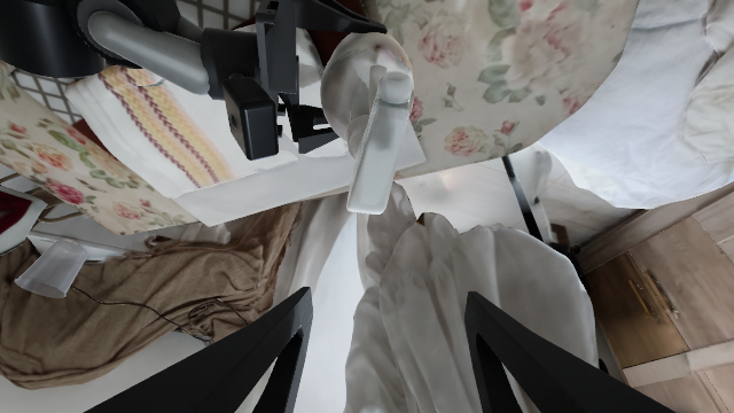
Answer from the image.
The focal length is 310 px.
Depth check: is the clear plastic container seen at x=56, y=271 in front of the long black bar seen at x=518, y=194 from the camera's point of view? no
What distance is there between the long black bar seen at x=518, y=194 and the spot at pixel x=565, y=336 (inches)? ~12.1 in
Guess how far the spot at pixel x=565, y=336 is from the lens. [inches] ~14.5 in
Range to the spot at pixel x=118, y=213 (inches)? ~24.6 in
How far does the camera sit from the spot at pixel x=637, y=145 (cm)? ~68.1 cm
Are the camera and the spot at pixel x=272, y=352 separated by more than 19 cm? no
